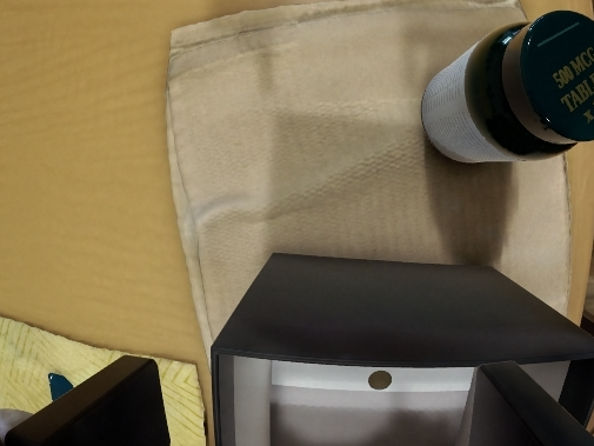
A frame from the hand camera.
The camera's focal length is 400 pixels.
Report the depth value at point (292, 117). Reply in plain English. Close to 19.5cm.
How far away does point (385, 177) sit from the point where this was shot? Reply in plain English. Around 19.5cm.
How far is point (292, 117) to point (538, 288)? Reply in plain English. Approximately 16.9cm.
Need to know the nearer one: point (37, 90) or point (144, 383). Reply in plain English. Point (144, 383) is in front.
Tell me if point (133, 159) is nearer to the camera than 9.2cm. no
